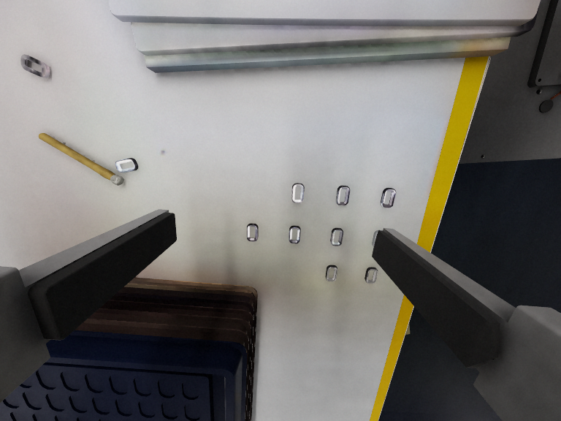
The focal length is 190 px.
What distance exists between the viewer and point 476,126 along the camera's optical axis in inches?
18.92

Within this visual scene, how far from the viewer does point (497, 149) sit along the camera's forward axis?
495 mm

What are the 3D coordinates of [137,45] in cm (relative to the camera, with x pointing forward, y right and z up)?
(11.2, -8.3, 9.5)

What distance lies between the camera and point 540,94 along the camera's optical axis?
458 millimetres

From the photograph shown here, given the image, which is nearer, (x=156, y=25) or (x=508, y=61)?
(x=156, y=25)

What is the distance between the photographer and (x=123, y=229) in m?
0.059

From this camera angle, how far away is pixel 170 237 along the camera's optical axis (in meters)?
0.076

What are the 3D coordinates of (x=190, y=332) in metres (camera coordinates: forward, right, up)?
(0.133, -0.062, -0.084)

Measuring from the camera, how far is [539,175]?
87.2cm

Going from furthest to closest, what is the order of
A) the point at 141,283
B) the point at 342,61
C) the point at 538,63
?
the point at 538,63 → the point at 141,283 → the point at 342,61

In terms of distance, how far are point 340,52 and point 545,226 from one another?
1508 mm

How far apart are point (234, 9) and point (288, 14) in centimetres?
2.9

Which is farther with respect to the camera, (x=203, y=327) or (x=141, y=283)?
(x=141, y=283)

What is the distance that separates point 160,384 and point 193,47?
0.686 feet

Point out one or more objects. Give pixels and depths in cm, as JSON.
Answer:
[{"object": "flat rectangular slab", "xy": [326, 47], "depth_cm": 11.6}]

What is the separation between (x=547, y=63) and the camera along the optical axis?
16.83 inches

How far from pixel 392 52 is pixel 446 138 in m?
0.071

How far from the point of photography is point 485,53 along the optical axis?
11.9 cm
